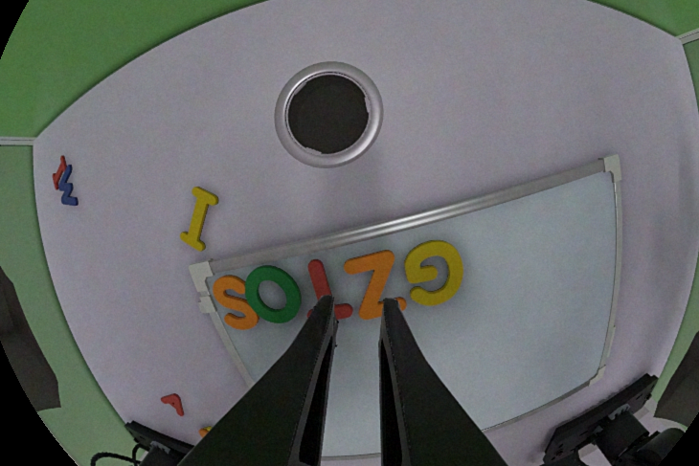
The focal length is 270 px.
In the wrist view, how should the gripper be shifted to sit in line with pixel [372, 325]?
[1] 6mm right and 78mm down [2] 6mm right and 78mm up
1

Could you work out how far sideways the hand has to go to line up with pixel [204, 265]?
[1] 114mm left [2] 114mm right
1

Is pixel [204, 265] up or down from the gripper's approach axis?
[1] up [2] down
2

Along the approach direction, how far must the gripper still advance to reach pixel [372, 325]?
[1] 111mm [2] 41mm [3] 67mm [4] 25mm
2

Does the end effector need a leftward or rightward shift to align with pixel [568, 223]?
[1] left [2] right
2

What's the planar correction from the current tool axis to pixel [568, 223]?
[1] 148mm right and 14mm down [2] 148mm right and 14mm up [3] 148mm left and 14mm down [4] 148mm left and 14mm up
1

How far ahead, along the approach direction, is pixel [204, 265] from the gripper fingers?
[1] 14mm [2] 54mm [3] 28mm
2

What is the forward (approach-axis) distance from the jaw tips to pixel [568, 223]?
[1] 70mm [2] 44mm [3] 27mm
1

